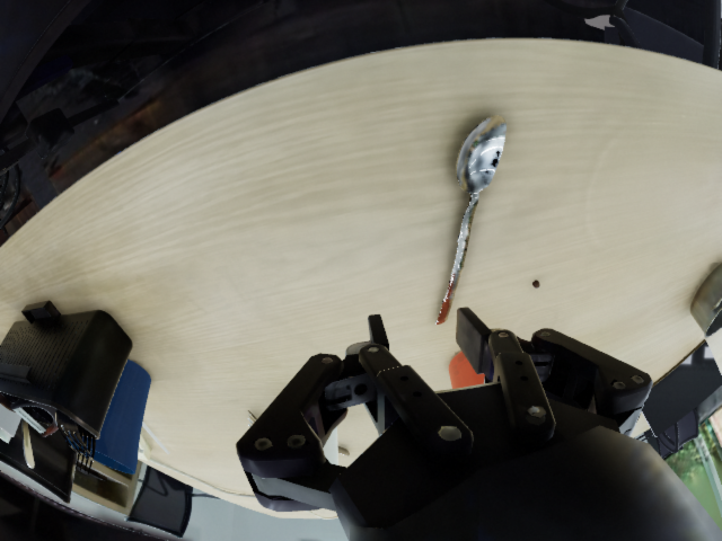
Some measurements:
### Depth reading at the dark flat panel @ (686, 393)? Reply in plain English.
About 42.4 cm from the camera.

### I want to know how far the fork @ (61, 419) is from the camera. Reply in plain English.
It's roughly 14.8 cm from the lens.

### Say which is nearer to the lens: the point at (609, 215) or the silver spoon @ (473, 159). Reply in plain English.
Going with the silver spoon @ (473, 159).

### What's the depth of the point at (156, 346) in this frame? Reply in plain English.
Close to 27.0 cm.

### I'm trying to figure out if the point at (216, 299) or the point at (547, 197) is closer to the camera. Which? Reply in plain English.
The point at (547, 197) is in front.

### Please estimate how far the silver spoon @ (473, 159) lies from the dark flat panel @ (686, 393). Reply in plain English.
Approximately 84.7 cm.

### does the black cutlery caddy @ (79, 372) sit further than 40 cm away from the lens
no

